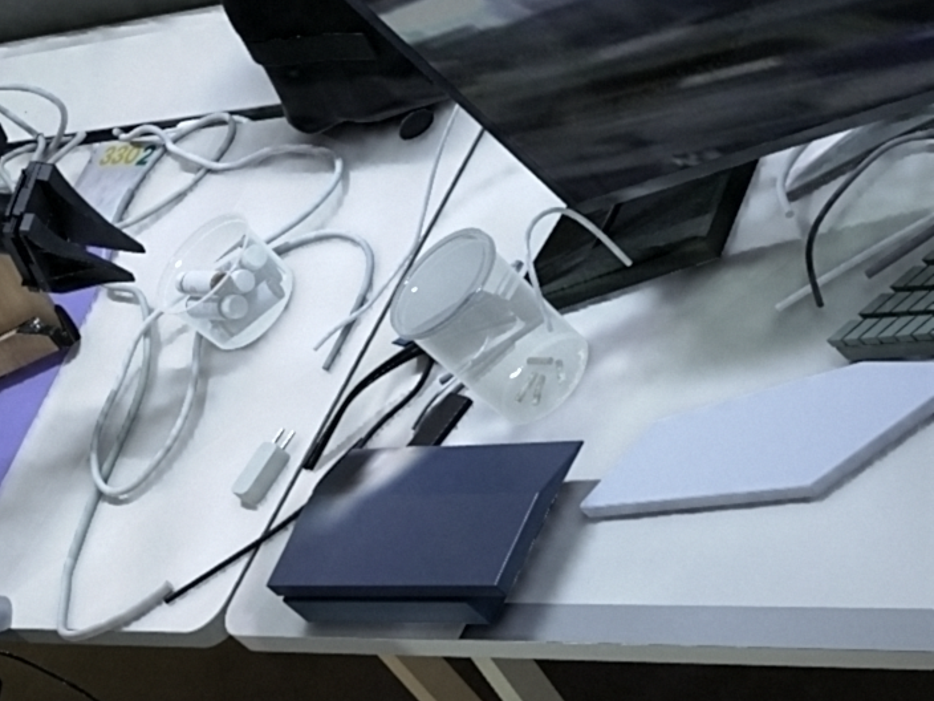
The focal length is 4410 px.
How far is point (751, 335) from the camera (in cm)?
349.5
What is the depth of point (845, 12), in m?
3.272
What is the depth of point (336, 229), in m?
4.090
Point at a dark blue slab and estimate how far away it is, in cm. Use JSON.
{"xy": [419, 537], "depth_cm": 355.8}
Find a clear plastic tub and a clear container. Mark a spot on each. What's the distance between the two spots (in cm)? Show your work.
Clear plastic tub: at (246, 295), depth ~ 403.9 cm
Clear container: at (491, 333), depth ~ 358.0 cm
Gap across the image ~ 20.3 cm
Depth gap = 403.9 - 358.0 = 45.9 cm
Distance = sqrt(gap across the image**2 + depth gap**2) = sqrt(20.3**2 + 45.9**2) = 50.2 cm
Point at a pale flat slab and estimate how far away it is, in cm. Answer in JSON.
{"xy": [750, 436], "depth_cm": 338.5}
